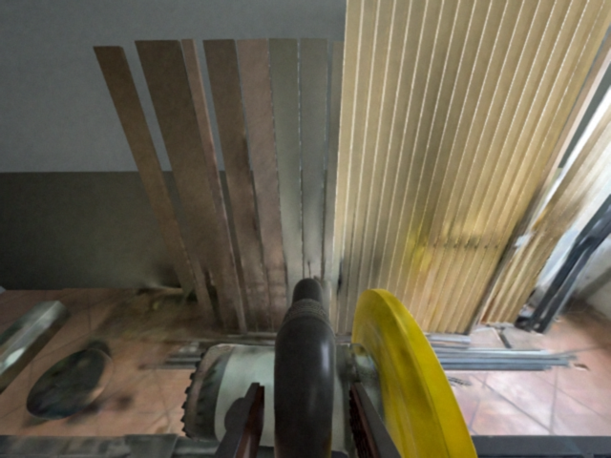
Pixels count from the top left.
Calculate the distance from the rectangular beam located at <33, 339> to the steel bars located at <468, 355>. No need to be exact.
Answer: 2.20 metres
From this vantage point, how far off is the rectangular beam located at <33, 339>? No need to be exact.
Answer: 0.60 metres
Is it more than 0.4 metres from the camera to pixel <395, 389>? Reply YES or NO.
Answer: NO
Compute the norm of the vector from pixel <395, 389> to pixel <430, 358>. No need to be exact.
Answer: 0.06 metres
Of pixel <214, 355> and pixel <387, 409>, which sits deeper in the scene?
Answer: Pixel <214, 355>
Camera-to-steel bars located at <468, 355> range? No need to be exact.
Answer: 1.45 metres
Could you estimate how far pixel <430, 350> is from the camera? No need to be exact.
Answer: 0.18 metres
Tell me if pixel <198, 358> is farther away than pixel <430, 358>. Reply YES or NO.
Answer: YES
